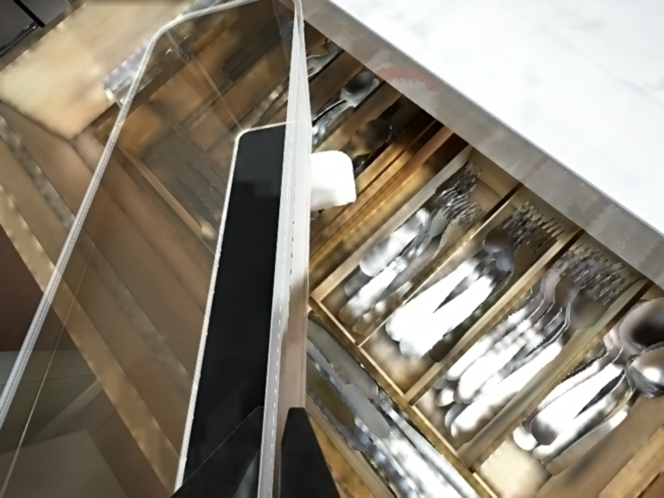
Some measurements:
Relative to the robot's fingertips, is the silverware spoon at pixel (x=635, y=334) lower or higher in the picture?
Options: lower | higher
higher
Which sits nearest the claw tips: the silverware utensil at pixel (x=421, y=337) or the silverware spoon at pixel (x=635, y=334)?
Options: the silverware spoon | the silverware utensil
the silverware utensil
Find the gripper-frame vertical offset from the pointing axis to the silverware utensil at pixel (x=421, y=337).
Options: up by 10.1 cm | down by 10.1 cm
down by 10.1 cm
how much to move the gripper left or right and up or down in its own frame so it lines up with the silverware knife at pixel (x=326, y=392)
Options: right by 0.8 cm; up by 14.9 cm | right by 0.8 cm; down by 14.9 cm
right by 0.8 cm; down by 14.9 cm
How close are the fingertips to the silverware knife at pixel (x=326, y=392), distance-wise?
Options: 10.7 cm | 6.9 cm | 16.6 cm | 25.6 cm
25.6 cm
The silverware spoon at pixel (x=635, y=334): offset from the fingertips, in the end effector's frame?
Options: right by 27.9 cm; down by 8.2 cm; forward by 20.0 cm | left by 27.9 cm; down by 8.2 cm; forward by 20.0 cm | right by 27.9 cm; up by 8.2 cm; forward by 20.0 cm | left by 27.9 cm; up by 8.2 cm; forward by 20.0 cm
right by 27.9 cm; down by 8.2 cm; forward by 20.0 cm
